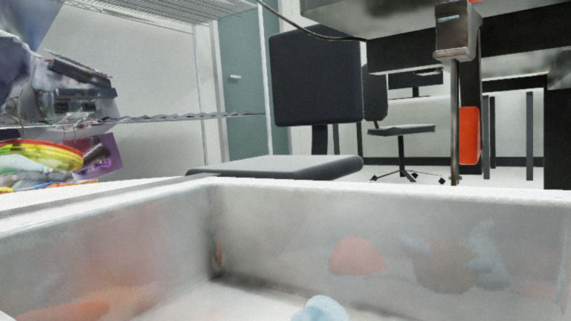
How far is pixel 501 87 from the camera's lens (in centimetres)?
123.1

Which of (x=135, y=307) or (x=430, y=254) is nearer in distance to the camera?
(x=430, y=254)

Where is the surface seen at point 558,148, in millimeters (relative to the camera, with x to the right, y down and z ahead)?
(857, -38, 1147)

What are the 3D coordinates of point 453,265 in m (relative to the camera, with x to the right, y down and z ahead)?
(0.082, 0.052, 0.179)

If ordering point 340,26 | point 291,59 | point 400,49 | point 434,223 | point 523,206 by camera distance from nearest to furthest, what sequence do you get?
point 523,206 → point 434,223 → point 400,49 → point 340,26 → point 291,59

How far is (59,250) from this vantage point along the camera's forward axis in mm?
186

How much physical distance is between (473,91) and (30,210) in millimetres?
379

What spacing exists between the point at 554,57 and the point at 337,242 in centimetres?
95.8

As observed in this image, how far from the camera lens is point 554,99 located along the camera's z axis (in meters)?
1.138

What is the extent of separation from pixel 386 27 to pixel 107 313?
1.435 ft

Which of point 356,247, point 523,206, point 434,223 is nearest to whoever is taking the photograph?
point 523,206

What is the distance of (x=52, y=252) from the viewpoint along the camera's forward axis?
0.601ft

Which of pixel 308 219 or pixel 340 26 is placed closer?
pixel 308 219

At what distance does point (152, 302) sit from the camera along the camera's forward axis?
0.223 metres

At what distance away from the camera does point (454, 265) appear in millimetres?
179

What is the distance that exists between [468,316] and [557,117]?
1.244 metres

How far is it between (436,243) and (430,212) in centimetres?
1.5

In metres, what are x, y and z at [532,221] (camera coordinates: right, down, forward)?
(0.108, 0.027, 0.160)

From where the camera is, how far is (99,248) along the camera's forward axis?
20.2 cm

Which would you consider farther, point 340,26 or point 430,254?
point 340,26

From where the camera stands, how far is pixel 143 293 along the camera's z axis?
0.219 meters

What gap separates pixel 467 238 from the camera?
0.175 meters
